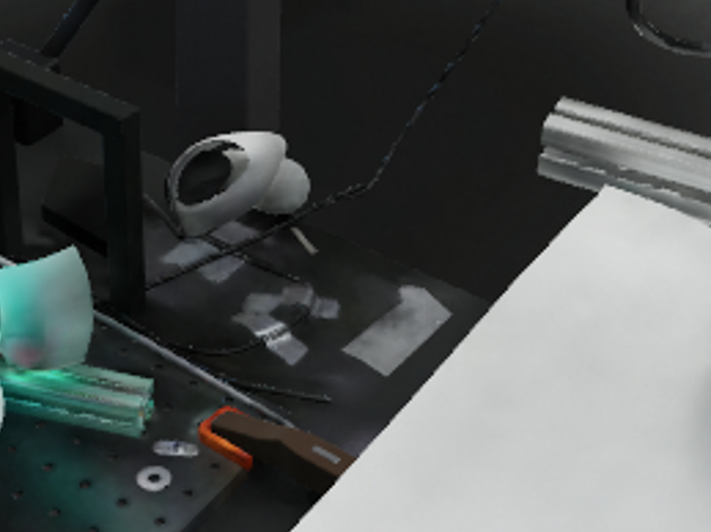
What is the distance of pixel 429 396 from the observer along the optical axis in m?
0.895

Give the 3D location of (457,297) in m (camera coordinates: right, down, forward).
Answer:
(0.067, 0.021, 1.127)

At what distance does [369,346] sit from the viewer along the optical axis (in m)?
1.082

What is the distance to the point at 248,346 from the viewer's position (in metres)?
1.072

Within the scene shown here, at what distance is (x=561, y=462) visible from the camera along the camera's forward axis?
87.8 centimetres

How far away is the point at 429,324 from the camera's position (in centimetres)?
110.2

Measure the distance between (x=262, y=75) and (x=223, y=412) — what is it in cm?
63.2

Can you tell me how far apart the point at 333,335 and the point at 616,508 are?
0.930 ft

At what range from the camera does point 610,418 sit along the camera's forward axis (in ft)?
2.979

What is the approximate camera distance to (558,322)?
952 mm

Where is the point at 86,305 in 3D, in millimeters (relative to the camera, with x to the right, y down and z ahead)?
(-151, 22, 974)

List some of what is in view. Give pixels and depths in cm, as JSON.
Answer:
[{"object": "white rounded gadget", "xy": [284, 193], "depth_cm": 116.4}]

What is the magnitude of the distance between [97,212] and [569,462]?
1.378ft

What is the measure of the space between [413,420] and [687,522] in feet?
0.485

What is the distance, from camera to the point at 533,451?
0.879 meters
